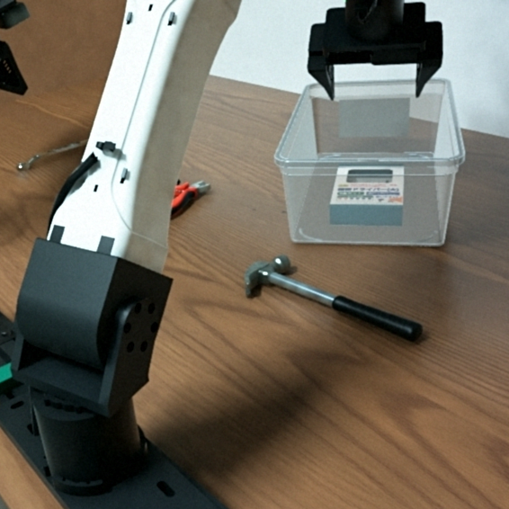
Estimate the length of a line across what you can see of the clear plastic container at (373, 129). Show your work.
Physical span ≈ 17.9 cm
Edge pixels: (275, 161), (462, 161)
Apparent span = 462 - 275 = 187 px
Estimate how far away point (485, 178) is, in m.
0.910
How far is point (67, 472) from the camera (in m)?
0.464
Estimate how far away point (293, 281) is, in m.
0.705
